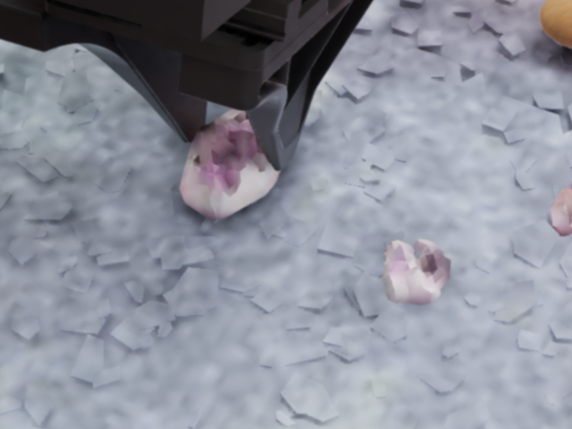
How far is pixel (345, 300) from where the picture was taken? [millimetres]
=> 443 mm
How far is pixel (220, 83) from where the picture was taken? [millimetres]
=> 351 mm
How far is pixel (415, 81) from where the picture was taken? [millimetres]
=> 500 mm
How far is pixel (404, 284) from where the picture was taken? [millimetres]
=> 438 mm
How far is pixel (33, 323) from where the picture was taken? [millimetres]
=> 445 mm
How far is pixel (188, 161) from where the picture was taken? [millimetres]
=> 472 mm
